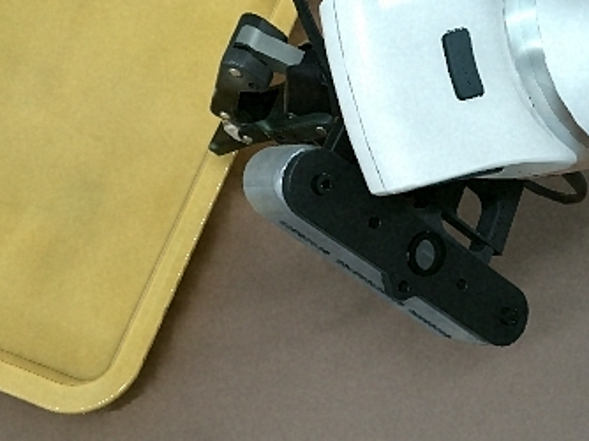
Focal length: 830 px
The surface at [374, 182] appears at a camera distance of twenty-six centimetres.
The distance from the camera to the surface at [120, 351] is forty-three centimetres.
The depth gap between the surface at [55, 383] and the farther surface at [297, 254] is seven centimetres.
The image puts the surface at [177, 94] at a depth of fifty-three centimetres.
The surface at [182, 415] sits forty-five centimetres from the camera.
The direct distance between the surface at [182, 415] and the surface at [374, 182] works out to twenty-five centimetres.
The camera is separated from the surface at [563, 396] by forty-six centimetres.
